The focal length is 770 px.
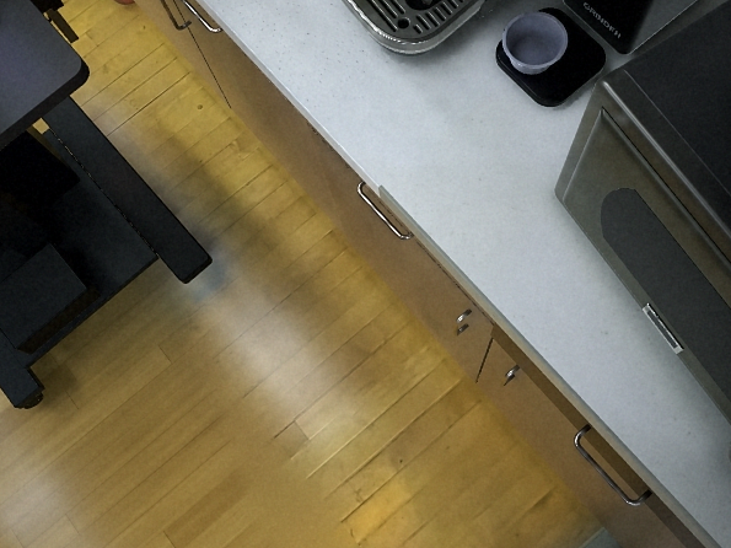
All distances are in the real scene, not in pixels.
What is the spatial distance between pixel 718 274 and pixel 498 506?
3.635 feet

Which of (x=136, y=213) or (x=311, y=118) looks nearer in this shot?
(x=311, y=118)

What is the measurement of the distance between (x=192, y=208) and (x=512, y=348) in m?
1.101

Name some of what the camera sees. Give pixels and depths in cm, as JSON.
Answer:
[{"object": "small cup", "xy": [533, 38], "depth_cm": 95.0}]

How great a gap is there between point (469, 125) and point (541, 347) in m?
0.284

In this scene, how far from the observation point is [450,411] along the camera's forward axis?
1.695 metres

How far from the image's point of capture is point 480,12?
966mm

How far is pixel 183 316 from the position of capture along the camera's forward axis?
1.808m

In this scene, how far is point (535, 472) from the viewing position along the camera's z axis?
164.4cm

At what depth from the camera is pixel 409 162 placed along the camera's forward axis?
3.076ft

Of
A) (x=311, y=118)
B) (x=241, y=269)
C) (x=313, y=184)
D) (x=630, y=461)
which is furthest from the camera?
(x=241, y=269)

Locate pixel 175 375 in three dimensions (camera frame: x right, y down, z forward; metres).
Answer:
(-0.438, 0.233, 1.771)

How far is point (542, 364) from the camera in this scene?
863mm

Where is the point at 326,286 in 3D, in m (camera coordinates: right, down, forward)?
(-0.092, 0.030, 1.797)

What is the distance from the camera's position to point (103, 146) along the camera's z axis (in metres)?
1.844

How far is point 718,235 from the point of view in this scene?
2.014 ft

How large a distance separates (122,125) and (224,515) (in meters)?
0.997

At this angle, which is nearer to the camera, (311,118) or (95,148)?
(311,118)
